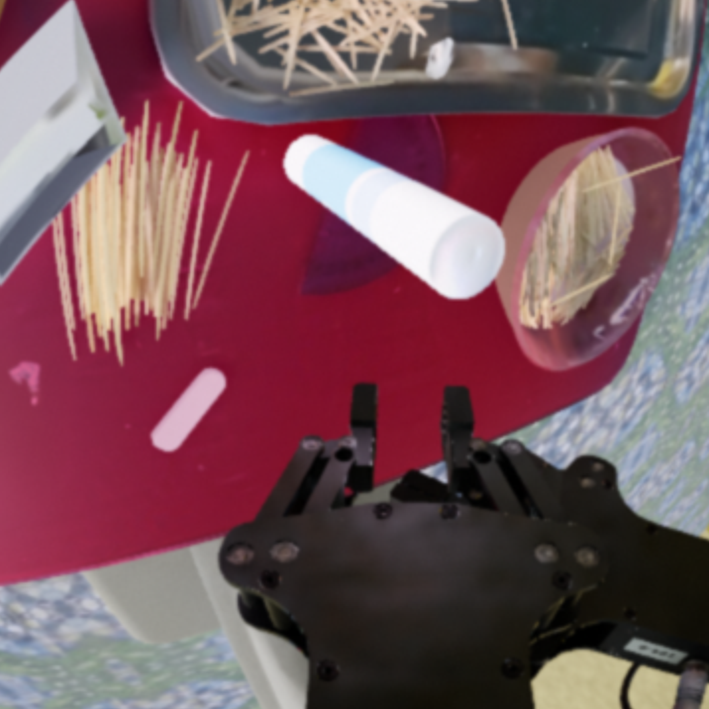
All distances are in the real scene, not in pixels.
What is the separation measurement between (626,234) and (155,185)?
0.919 ft

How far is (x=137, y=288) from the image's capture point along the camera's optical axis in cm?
18.3

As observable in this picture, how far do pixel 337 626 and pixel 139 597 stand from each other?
657 mm

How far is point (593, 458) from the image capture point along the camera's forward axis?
18.0cm

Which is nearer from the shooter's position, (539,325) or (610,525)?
(610,525)

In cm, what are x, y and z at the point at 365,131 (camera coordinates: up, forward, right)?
(8.8, 19.0, 0.3)

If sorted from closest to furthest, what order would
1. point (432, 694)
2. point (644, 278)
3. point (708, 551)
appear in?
point (432, 694), point (708, 551), point (644, 278)

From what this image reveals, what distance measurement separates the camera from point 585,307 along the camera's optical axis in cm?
31.3

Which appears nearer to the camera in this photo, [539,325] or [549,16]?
[549,16]

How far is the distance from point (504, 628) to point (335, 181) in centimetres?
12.8

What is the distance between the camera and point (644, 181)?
26.6 centimetres

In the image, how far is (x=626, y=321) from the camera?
0.301m

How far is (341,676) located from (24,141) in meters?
0.103

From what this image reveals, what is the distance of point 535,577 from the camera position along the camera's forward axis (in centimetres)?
10.2

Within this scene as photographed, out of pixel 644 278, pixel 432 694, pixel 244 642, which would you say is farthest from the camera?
pixel 244 642

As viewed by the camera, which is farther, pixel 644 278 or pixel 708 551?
pixel 644 278

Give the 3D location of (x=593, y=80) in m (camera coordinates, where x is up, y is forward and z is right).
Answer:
(0.145, 0.224, 0.127)

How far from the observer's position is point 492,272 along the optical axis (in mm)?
116

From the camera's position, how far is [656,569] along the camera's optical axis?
0.137 meters

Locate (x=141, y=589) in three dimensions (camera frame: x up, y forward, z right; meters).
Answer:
(-0.321, 0.605, -0.289)

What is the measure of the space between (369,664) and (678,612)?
4.07 inches

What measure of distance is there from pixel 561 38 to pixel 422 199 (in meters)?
0.167

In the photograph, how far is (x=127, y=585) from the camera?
590mm
